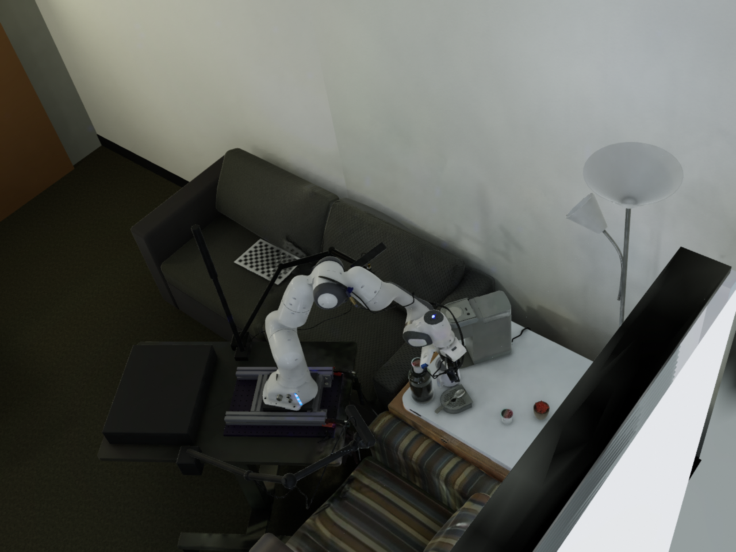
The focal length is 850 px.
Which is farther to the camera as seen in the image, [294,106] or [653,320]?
[294,106]

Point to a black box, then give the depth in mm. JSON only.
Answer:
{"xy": [152, 405], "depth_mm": 3420}

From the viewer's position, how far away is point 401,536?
3.296 m

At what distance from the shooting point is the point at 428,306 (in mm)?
3147

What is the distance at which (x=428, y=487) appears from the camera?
11.101 feet

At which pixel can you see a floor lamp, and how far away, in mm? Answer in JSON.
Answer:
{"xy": [639, 164], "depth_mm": 2539}

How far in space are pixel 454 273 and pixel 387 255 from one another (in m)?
0.362

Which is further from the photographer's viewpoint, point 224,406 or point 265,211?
point 265,211

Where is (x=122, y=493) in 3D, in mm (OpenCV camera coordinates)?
(-1196, 1056, 4114)

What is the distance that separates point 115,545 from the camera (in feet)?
12.889

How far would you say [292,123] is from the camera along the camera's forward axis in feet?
13.901

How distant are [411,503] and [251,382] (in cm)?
82.1

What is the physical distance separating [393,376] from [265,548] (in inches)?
34.90

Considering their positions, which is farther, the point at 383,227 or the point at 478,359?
the point at 383,227

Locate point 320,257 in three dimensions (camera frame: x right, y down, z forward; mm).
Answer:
(-204, -80, 3630)

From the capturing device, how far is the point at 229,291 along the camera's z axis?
4315 mm

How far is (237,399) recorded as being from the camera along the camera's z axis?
11.409 ft

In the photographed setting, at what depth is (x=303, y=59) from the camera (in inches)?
150.54

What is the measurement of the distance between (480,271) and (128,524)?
2.041 m
